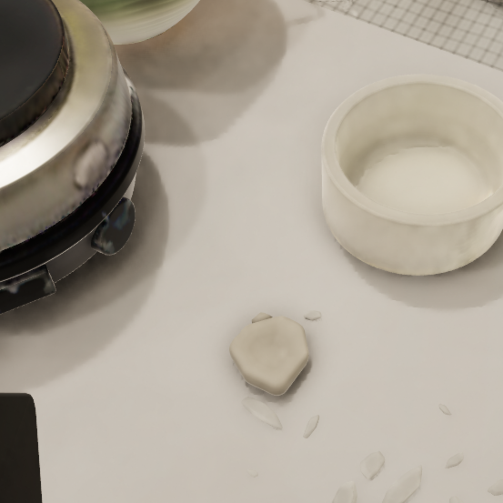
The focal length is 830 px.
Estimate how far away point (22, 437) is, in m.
0.074
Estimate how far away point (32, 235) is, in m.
0.276
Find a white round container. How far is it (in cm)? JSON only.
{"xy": [441, 159], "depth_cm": 34.6}
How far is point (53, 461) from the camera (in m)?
0.276
